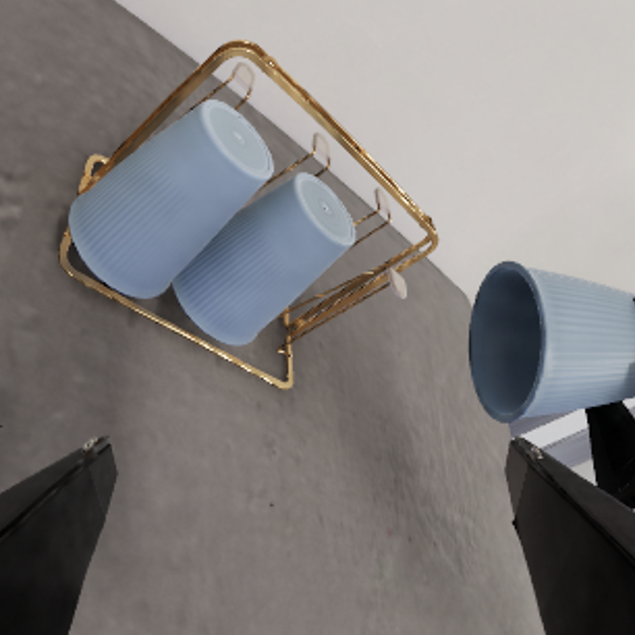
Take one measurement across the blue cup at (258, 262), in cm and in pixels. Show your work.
Real size: about 12.6 cm
Opposite edges: (194, 323), (332, 193)
Apparent size = sqrt((332 - 194)^2 + (323 - 193)^2) = 190 px
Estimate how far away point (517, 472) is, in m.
0.120
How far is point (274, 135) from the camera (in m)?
0.704
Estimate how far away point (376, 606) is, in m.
0.460
